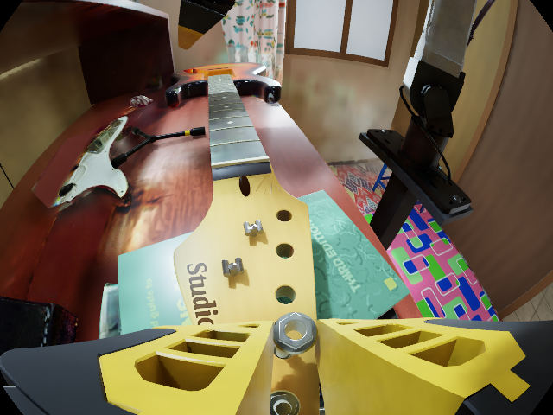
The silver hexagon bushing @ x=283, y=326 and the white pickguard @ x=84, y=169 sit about 36 centimeters from each other.
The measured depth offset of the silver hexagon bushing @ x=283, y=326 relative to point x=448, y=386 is 5 centimeters.
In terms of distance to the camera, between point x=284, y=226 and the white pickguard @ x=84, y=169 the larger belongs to the white pickguard @ x=84, y=169.
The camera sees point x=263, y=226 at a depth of 13 centimeters.
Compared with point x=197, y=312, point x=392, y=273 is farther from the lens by 5 centimeters.
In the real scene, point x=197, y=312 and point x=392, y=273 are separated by 12 centimeters, point to point.
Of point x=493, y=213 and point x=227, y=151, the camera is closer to point x=227, y=151.
